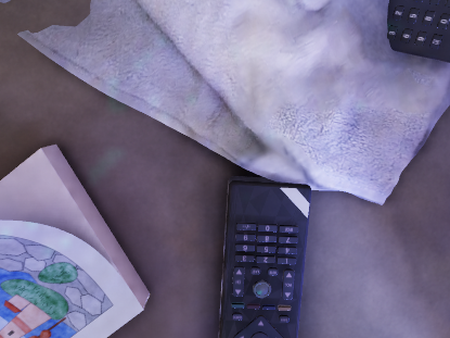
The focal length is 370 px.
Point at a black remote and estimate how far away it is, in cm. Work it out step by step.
Location: (251, 316)
Edges: (221, 285), (302, 291)
Apparent span = sqrt((302 - 221)^2 + (291 - 285)^2) = 81 px
Actual span: about 5.5 cm
Depth = focal length * actual span / apparent span = 370 * 5.5 / 81 = 25.1 cm
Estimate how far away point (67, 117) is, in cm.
26.1
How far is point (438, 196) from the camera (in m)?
0.279
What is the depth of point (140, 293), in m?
0.252
